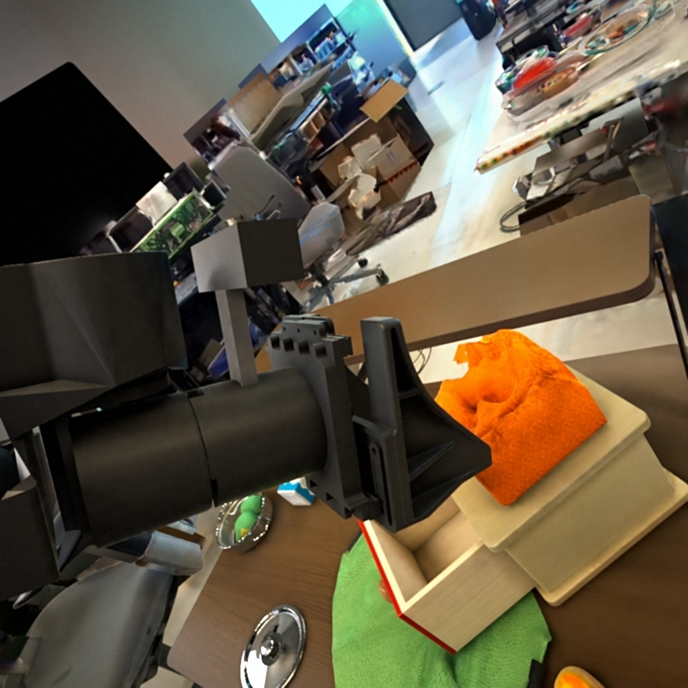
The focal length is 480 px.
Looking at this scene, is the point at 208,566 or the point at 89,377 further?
the point at 208,566

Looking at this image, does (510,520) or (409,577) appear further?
(409,577)

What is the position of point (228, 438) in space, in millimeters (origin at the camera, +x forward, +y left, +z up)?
(206, 50, -41)

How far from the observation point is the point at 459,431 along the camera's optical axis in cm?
25.9

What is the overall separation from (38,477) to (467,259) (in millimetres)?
545

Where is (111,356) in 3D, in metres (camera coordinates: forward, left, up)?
(0.178, 0.087, -0.005)

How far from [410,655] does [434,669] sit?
0.109ft

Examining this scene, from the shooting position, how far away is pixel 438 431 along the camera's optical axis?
0.252 metres

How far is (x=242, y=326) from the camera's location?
0.728ft

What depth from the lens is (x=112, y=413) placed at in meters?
0.202

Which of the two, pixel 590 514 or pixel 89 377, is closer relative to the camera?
pixel 89 377

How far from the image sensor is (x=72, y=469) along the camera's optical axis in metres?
0.184

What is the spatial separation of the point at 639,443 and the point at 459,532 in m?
0.203

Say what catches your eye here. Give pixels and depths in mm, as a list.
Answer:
- silver lid [279, 629]: 566 mm

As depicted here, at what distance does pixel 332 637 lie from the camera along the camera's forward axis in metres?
0.517

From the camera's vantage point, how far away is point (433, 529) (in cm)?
50.2

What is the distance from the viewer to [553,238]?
1.749 ft

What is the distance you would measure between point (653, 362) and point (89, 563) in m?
1.536
